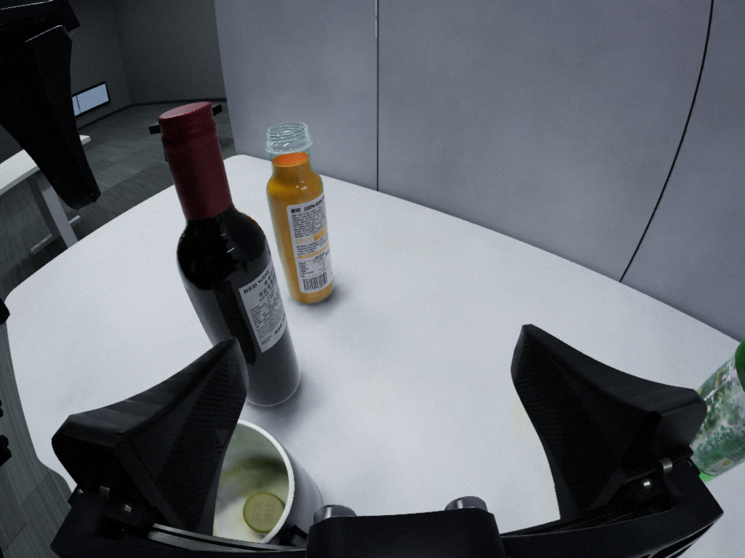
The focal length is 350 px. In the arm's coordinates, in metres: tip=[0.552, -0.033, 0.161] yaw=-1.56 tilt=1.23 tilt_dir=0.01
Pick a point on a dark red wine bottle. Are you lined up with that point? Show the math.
Dark red wine bottle: pixel (244, 293)
Where the gripper would land, going straight down: (379, 483)
Offset right in the image: about -0.076 m
Offset up in the image: about 0.071 m
Image right, in the arm's axes = (cos(yaw), sin(yaw)) = (cos(-1.56), sin(-1.56)) = (0.011, -1.000)
Image up, in the arm's axes = (-sin(yaw), cos(yaw)) = (1.000, 0.011)
Move = offset right * image right + offset up * image up = -0.076 * (0.011, -1.000) + 0.071 * (1.000, 0.011) = (0.070, 0.077) m
Target = tip + move = (0.552, -0.033) + (0.070, 0.077) = (0.622, 0.044) m
Distance to move = sqrt(0.070^2 + 0.077^2) = 0.104 m
Lined up (within 0.02 m)? 0.104 >= 0.02, so no
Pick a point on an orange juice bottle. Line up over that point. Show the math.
Orange juice bottle: pixel (311, 282)
Where the gripper would land, going straight down: (379, 483)
Offset right in the image: about -0.063 m
Offset up in the image: about 0.193 m
Image right, in the arm's axes = (cos(yaw), sin(yaw)) = (cos(-1.56), sin(-1.56)) = (0.011, -1.000)
Image up, in the arm's axes = (-sin(yaw), cos(yaw)) = (1.000, 0.011)
Move = offset right * image right + offset up * image up = -0.063 * (0.011, -1.000) + 0.193 * (1.000, 0.011) = (0.192, 0.065) m
Target = tip + move = (0.552, -0.033) + (0.192, 0.065) = (0.744, 0.032) m
Distance to move = sqrt(0.192^2 + 0.065^2) = 0.203 m
Lined up before moving (within 0.02 m)? 0.203 >= 0.02, so no
